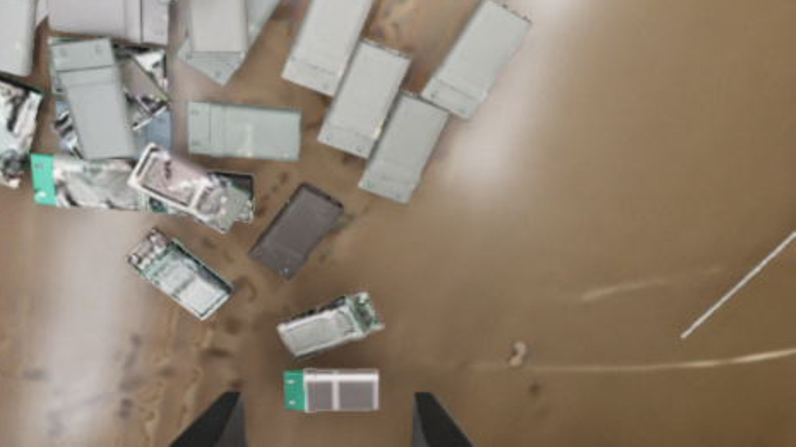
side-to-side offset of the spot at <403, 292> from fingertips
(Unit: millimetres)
13 millimetres to the right, approximately.
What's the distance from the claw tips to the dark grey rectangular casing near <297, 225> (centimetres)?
About 3.4 centimetres straight-line.
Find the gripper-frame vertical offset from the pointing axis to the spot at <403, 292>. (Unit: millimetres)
Move the gripper 18 millimetres up.
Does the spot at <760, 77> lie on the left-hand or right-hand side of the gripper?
Right, judging by the image.
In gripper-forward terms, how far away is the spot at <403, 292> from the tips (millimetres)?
Roughly 11 millimetres.
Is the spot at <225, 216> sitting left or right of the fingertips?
I'm going with left.
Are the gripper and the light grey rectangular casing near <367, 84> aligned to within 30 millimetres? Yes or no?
No
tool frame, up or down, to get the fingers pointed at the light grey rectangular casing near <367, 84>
Move the gripper up.
